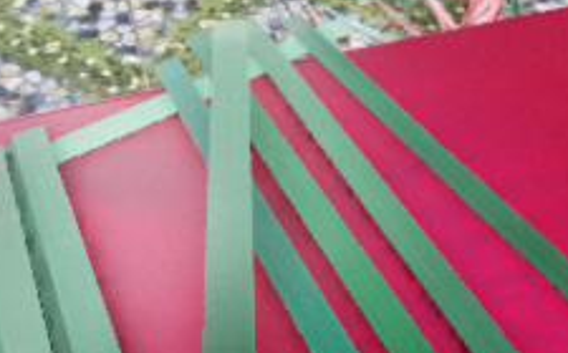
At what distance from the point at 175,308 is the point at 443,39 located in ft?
0.739

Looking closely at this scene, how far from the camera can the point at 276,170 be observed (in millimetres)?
192

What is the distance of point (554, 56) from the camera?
26.4 centimetres

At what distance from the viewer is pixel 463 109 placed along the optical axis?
0.233 meters

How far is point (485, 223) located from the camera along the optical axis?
0.193 metres

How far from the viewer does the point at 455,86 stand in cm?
24.3

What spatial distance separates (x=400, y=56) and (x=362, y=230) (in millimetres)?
122

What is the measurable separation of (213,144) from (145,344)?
82 millimetres

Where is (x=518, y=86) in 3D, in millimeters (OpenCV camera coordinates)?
(128, -48, 247)

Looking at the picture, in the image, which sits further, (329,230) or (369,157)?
(369,157)

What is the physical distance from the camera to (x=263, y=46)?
0.241 m

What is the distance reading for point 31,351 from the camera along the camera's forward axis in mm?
129

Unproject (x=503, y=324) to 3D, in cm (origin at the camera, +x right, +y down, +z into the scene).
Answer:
(8.5, 6.1, 16.6)

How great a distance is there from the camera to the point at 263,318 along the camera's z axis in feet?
0.513

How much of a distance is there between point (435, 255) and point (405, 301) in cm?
2.4

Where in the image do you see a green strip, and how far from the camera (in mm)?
[230,119], 159 mm

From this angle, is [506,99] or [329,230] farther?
[506,99]
